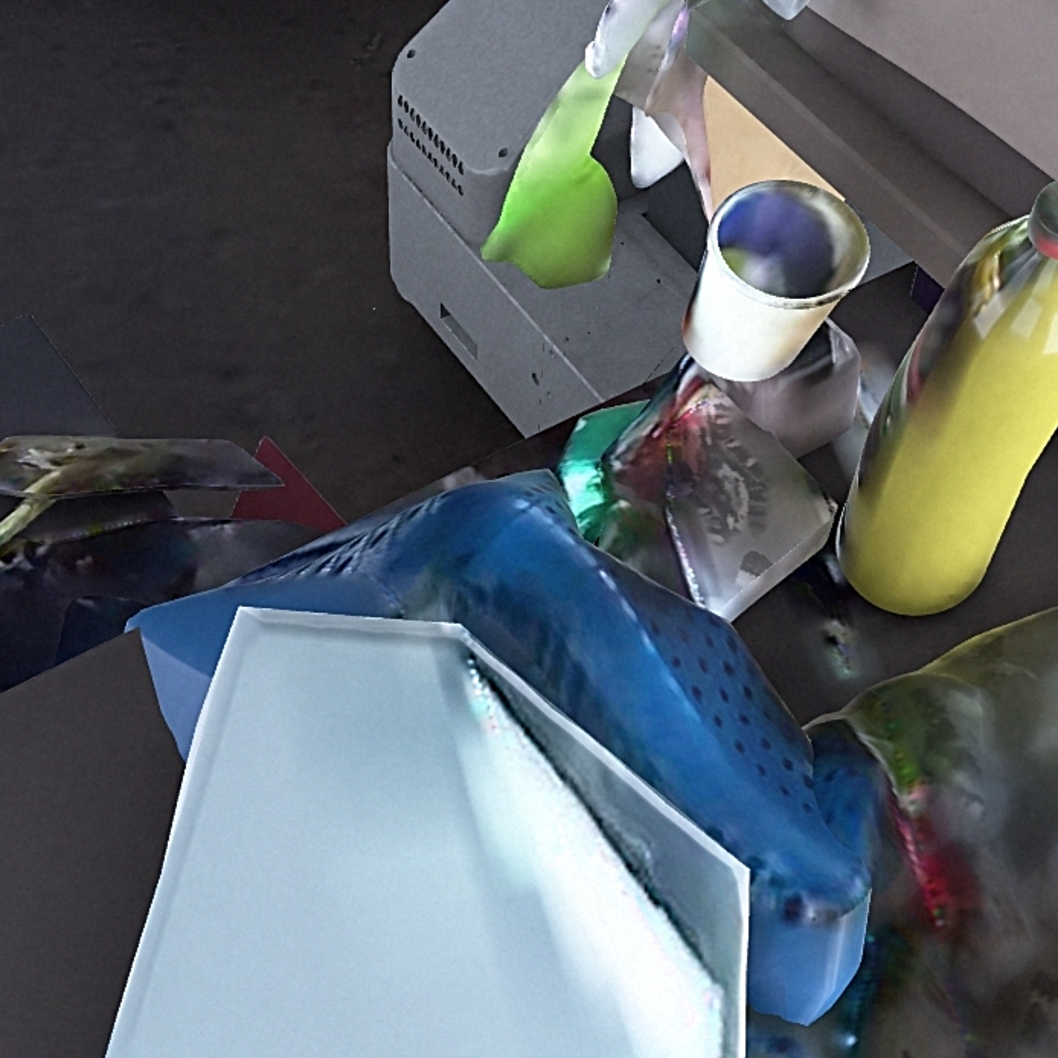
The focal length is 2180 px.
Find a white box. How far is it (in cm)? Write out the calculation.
Position in the image: (418, 936)
Endpoints: (131, 972), (745, 1020)
Span in the image = √((745 - 131)² + (1020 - 972)²) = 616 px
Real span ≈ 27.0 cm
Depth = focal length · real span / span in the image = 2180 · 27.0 / 616 = 95.6 cm
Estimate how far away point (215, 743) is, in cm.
103.4
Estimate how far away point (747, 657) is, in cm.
112.6
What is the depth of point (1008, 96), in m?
1.203
